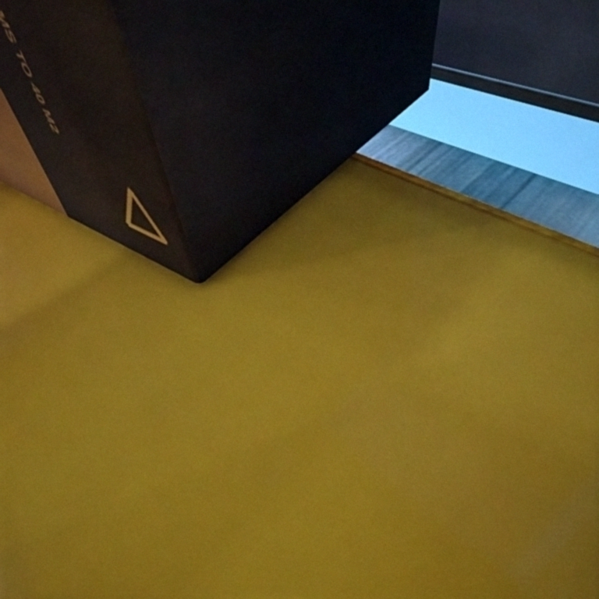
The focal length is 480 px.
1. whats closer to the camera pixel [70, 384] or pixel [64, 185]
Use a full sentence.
From the camera's viewpoint, the closer of pixel [70, 384] and pixel [64, 185] is pixel [70, 384].
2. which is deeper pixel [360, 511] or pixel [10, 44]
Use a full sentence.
Between pixel [360, 511] and pixel [10, 44], the one lying at greater depth is pixel [10, 44].
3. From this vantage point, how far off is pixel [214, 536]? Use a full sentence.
The scene depth at pixel [214, 536] is 18.0 centimetres.
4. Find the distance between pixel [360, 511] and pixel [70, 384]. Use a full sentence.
The distance from pixel [360, 511] to pixel [70, 384] is 14.9 centimetres.
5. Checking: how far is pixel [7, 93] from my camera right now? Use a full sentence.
Relative to the camera, pixel [7, 93] sits at a depth of 26.3 centimetres.
